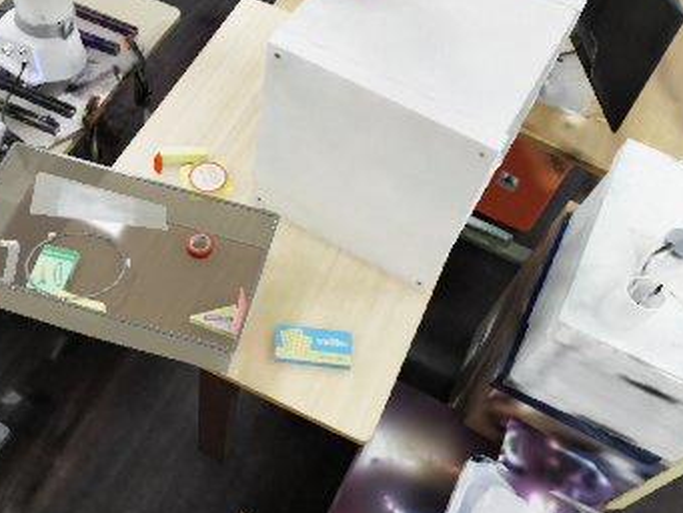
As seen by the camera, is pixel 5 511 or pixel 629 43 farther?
pixel 5 511

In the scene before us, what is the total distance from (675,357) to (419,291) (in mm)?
441

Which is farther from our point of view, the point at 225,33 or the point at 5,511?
the point at 5,511

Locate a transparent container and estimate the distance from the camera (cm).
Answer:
[163,263], 143.6 cm

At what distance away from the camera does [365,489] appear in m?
1.73

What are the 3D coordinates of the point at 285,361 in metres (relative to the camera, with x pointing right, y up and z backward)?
(-0.100, -0.184, -1.367)

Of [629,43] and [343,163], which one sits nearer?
[343,163]

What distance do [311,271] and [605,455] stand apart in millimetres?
730

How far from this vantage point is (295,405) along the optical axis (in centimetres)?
133.5

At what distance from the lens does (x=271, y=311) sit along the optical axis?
142.6cm

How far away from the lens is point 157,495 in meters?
2.04

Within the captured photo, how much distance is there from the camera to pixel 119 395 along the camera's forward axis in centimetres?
217.0

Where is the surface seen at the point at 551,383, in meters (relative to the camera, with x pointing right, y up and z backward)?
(0.386, -0.236, -1.501)

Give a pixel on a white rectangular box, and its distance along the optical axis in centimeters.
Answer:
(593, 377), 143.2 centimeters

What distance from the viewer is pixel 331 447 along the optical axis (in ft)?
7.21

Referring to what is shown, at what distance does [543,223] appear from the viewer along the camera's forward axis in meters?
2.76

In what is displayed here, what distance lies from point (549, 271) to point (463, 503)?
20.79 inches

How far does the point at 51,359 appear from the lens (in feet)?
7.19

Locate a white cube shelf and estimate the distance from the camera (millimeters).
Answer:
[441, 37], 1277 millimeters

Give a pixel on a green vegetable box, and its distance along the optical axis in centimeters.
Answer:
(57, 259), 138.1 centimeters

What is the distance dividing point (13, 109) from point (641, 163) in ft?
4.22
